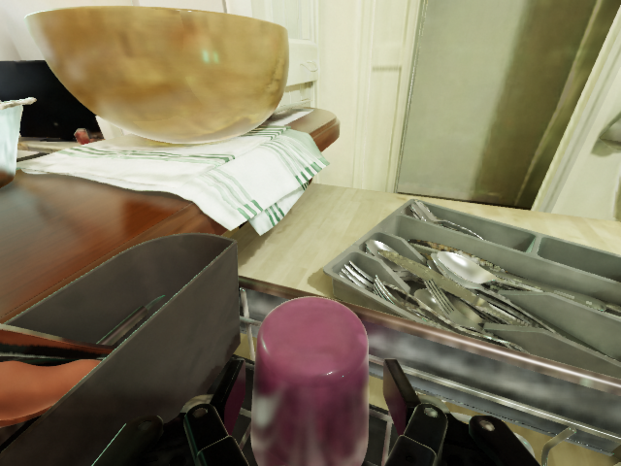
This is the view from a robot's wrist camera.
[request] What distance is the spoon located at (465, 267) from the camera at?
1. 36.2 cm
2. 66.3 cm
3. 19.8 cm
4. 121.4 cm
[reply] 1.
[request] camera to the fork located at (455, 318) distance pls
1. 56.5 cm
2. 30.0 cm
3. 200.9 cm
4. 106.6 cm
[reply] 2.
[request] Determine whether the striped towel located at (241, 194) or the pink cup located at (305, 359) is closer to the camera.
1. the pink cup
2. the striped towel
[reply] 1.
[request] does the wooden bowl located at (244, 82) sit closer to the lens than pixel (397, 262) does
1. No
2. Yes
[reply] 2.
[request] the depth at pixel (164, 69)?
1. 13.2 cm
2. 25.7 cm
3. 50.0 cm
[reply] 2.
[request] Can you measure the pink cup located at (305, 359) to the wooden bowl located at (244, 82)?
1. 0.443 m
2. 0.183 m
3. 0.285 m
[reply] 3.
